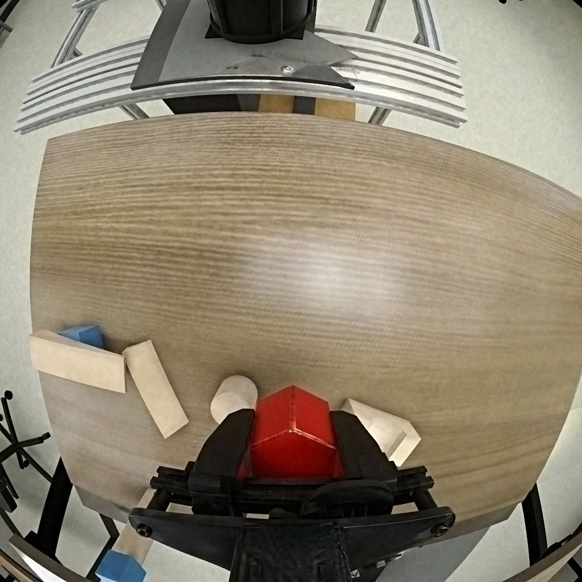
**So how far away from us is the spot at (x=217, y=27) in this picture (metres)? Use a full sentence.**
From the viewpoint of this photo, the spot at (x=217, y=27) is 0.156 m away.

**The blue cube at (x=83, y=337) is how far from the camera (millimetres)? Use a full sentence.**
Along the camera's viewing axis, the blue cube at (x=83, y=337) is 173 mm out.

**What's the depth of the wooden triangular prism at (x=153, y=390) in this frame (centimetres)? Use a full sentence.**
The distance between the lens and the wooden triangular prism at (x=153, y=390) is 18.7 cm.

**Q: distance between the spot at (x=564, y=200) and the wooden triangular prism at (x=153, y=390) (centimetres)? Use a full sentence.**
Measured in 3D, the distance from the spot at (x=564, y=200) to the wooden triangular prism at (x=153, y=390) is 42.7 cm.

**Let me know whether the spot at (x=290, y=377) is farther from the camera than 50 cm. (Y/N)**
N.

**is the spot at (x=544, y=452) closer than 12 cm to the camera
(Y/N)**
N.

